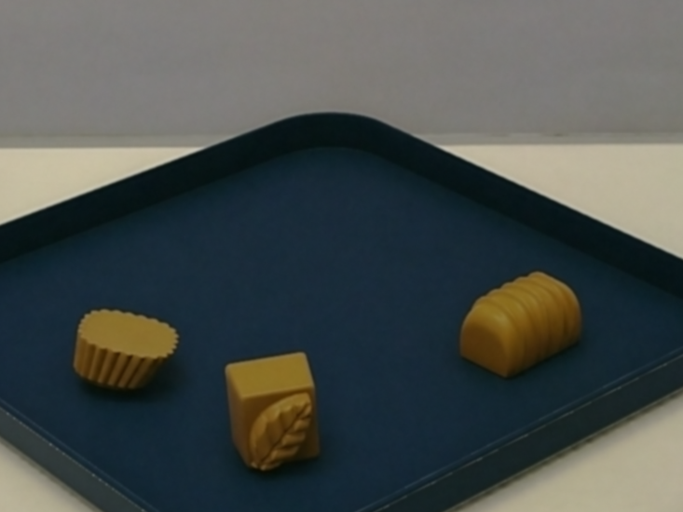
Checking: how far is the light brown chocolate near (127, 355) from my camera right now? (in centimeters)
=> 58.9 cm
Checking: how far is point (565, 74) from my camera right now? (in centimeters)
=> 77.7 cm
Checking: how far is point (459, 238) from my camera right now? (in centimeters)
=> 67.6 cm
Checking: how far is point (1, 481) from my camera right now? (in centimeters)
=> 56.8 cm
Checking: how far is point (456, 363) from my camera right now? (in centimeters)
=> 61.1 cm
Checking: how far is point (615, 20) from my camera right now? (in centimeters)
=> 76.7 cm
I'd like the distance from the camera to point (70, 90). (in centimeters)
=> 78.9 cm
